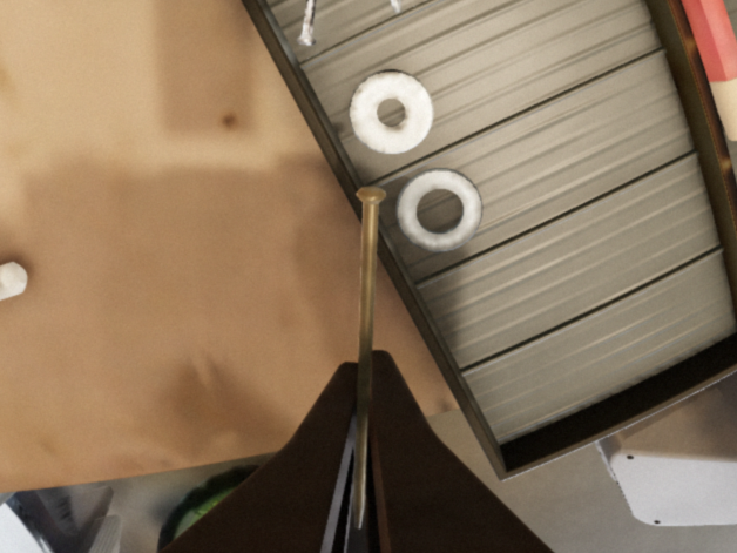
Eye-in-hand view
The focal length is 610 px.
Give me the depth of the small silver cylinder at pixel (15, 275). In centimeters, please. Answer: 14.6 centimeters
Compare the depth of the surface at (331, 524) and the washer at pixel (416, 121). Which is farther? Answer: the washer at pixel (416, 121)
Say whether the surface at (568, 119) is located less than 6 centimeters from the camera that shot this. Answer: no
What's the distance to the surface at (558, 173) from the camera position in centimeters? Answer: 13.9 centimeters
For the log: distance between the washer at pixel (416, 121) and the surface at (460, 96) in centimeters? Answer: 1.2 centimeters
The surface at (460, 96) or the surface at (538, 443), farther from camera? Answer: the surface at (538, 443)
